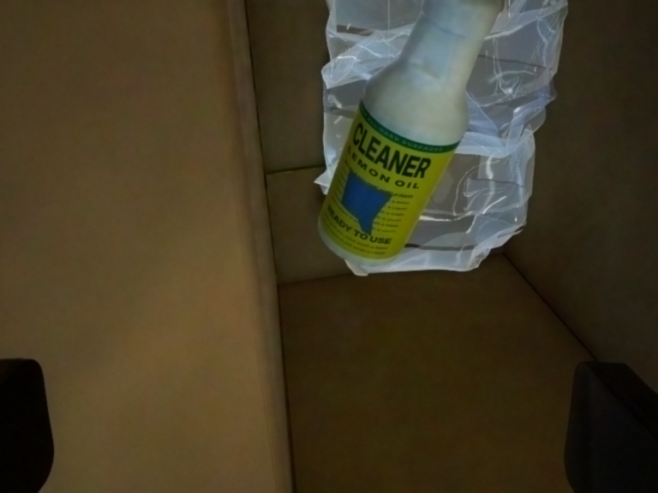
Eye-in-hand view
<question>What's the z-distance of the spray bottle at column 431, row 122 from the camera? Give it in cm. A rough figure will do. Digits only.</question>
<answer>31</answer>
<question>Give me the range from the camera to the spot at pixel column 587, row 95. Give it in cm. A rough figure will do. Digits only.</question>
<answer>34</answer>
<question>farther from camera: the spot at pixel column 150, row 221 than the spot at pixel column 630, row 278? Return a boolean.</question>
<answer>false</answer>
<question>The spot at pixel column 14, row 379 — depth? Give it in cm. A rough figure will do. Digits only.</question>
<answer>8</answer>
